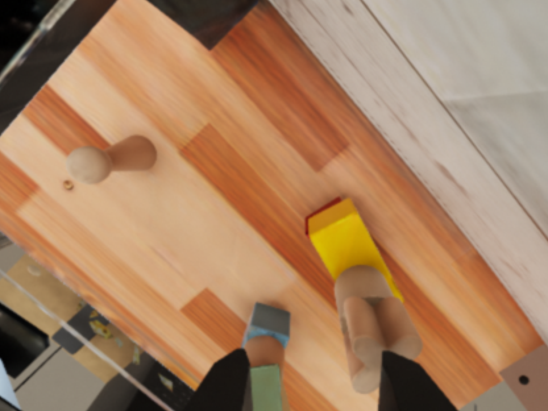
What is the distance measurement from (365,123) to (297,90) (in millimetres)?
50

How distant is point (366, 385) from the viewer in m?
0.117

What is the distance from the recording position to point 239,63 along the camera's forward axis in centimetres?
19.3

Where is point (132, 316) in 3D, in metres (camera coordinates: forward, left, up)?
(0.256, 0.110, -0.086)

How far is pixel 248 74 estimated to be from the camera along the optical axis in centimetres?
19.5

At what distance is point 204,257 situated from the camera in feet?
0.773

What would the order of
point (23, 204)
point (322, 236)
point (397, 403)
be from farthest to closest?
1. point (23, 204)
2. point (322, 236)
3. point (397, 403)

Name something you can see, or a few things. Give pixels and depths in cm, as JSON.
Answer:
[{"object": "yellow block", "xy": [345, 239], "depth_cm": 15.9}, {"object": "blue cube", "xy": [279, 322], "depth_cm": 22.7}, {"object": "wooden cylinder", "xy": [356, 279], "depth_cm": 14.9}]

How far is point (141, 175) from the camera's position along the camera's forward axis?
0.726 ft

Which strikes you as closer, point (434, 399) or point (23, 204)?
point (434, 399)

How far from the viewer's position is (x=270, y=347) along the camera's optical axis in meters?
0.205

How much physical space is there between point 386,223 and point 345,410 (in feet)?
0.556

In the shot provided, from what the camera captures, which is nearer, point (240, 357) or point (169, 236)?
point (240, 357)

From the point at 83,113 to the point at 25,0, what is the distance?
20.4 centimetres

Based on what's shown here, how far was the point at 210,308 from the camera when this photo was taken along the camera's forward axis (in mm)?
248

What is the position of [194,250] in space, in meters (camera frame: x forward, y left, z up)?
(0.235, 0.058, -0.033)

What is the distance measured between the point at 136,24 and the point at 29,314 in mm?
777

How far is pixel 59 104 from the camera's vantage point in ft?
0.696
